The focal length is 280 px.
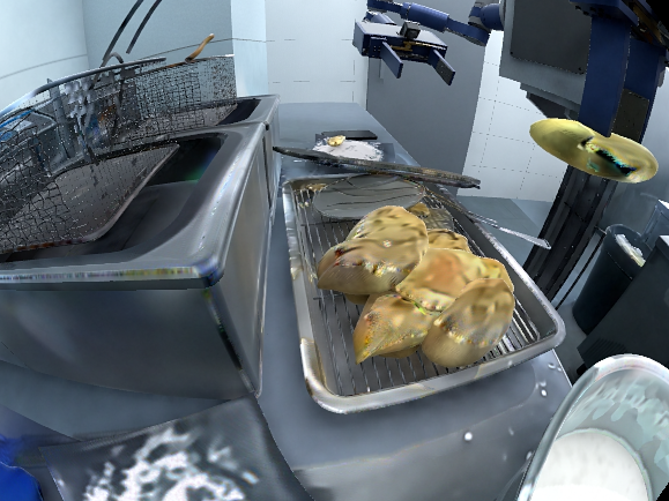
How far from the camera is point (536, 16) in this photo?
30.6cm

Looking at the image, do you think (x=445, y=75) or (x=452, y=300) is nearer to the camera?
(x=452, y=300)

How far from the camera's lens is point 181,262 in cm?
11.8

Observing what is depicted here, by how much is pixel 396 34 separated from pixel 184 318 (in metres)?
0.516

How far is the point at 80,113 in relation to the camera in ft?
0.349

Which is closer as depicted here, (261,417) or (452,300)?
(261,417)

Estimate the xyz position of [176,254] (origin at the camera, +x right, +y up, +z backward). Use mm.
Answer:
(-79, -2, -127)

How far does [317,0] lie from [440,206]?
182.3 cm

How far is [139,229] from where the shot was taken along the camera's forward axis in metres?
0.244

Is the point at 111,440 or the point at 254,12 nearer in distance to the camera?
the point at 111,440

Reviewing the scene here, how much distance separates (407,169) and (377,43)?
0.218 metres

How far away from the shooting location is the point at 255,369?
210 millimetres

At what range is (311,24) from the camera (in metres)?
1.467

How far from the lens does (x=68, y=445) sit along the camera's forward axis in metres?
0.123

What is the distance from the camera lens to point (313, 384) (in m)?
0.196

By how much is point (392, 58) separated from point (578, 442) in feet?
1.702

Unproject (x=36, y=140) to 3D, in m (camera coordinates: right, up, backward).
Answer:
(-0.396, 0.153, -0.208)
